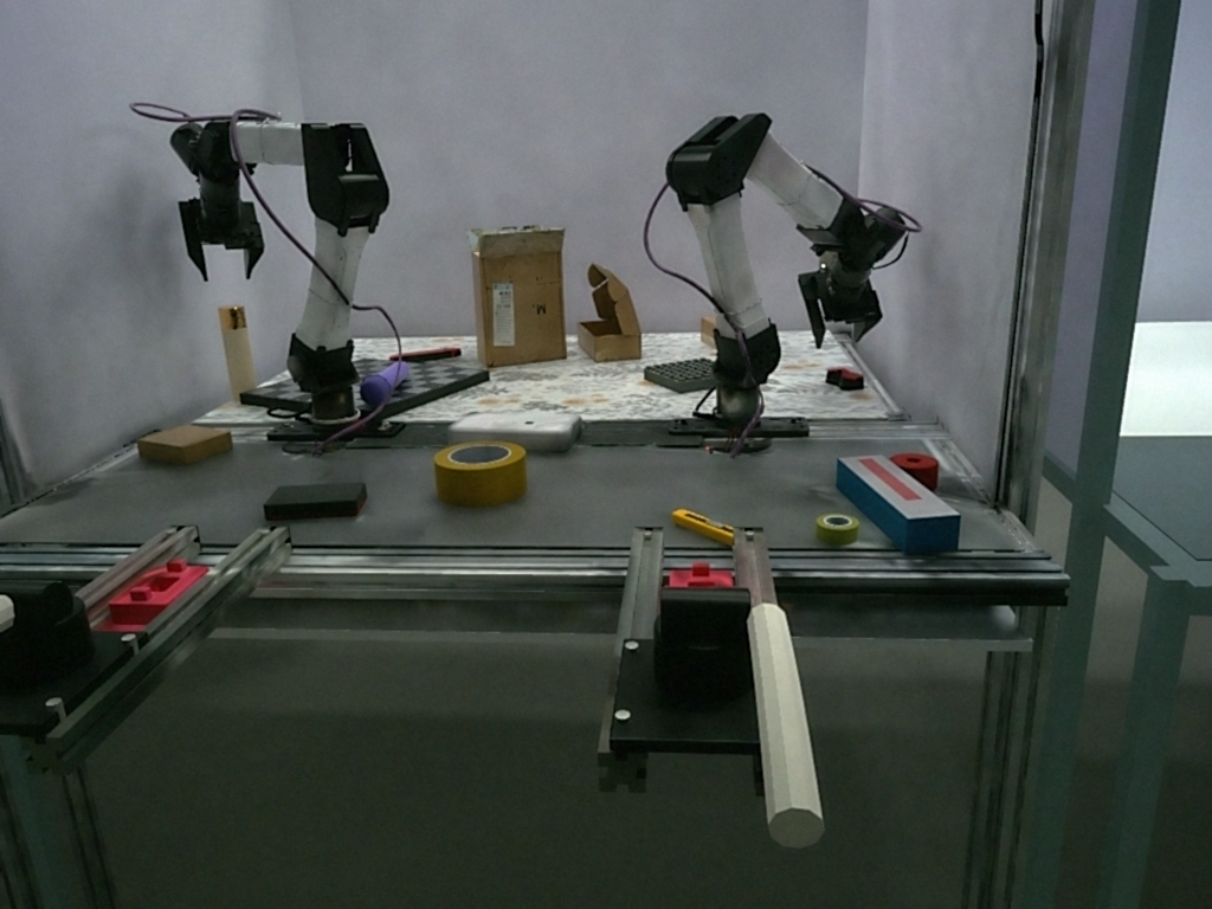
Compute the real length of the large brown cardboard box near <527, 270>.
[A] 0.54 m
[B] 1.02 m
[C] 0.28 m
[C] 0.28 m
width check, the large brown cardboard box near <527, 270> vs 0.3 m: is it wider
[A] Yes
[B] No
[B] No
Compute the depth of the flat cardboard box near <172, 440> in camera coordinates.
[A] 0.67 m
[B] 1.32 m
[B] 1.32 m
Which one is more in the foreground, the blue carton near <894, 489> or the open brown cardboard box near <625, 343>?
[A] the open brown cardboard box
[B] the blue carton
[B] the blue carton
